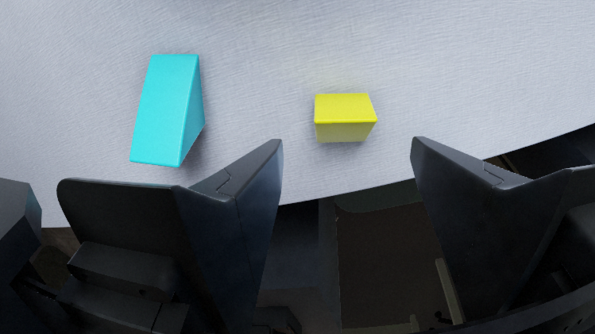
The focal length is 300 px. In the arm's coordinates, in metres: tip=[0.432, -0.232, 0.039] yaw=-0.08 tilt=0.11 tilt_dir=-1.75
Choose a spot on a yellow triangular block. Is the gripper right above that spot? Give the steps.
Yellow triangular block: pixel (350, 118)
Going straight down, the gripper lands at: (344, 126)
Error right in the picture ≈ 0.003 m
Error up in the picture ≈ 0.006 m
Picture right, in the arm's axes = (cos(yaw), sin(yaw)) = (cos(-0.08), sin(-0.08)) = (0.997, -0.080)
Picture up, in the arm's axes = (-sin(yaw), cos(yaw)) = (0.080, 0.997)
Move = error right × picture right + error up × picture up = 0.003 × (0.997, -0.080) + 0.006 × (0.080, 0.997) = (0.003, 0.006) m
New position = tip + move = (0.432, -0.232) + (0.003, 0.006) = (0.435, -0.226) m
Length of the move = √(0.003² + 0.006²) = 0.007 m
Lined up (within 0.02 m)? 0.007 < 0.02, so yes
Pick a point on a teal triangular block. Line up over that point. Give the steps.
Teal triangular block: pixel (176, 94)
Going straight down, the gripper lands at: (344, 126)
Error right in the picture ≈ -0.080 m
Error up in the picture ≈ 0.015 m
Picture right, in the arm's axes = (cos(yaw), sin(yaw)) = (cos(-0.08), sin(-0.08)) = (0.997, -0.080)
Picture up, in the arm's axes = (-sin(yaw), cos(yaw)) = (0.080, 0.997)
Move = error right × picture right + error up × picture up = -0.080 × (0.997, -0.080) + 0.015 × (0.080, 0.997) = (-0.079, 0.021) m
New position = tip + move = (0.432, -0.232) + (-0.079, 0.021) = (0.353, -0.211) m
Length of the move = √((-0.079)² + 0.021²) = 0.082 m
Lined up already (within 0.02 m)? 0.082 ≥ 0.02, so no
